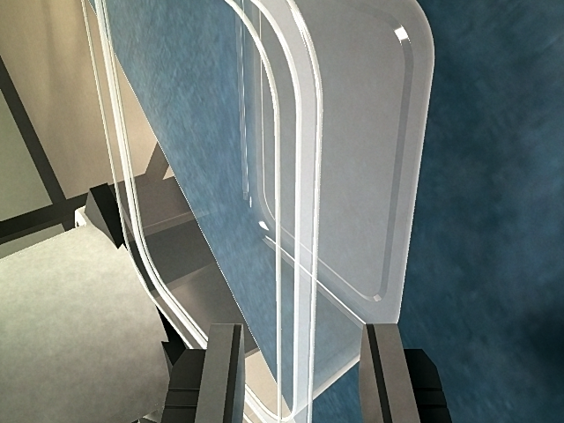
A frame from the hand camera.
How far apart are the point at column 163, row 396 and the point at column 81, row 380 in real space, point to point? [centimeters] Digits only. 6.3
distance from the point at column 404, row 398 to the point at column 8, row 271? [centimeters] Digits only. 40.4
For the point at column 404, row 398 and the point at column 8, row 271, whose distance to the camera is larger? point at column 8, row 271
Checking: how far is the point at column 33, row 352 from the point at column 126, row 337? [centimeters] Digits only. 5.9
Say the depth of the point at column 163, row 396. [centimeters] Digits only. 46.8
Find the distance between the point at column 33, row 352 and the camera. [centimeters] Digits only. 42.0
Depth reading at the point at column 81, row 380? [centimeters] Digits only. 43.3
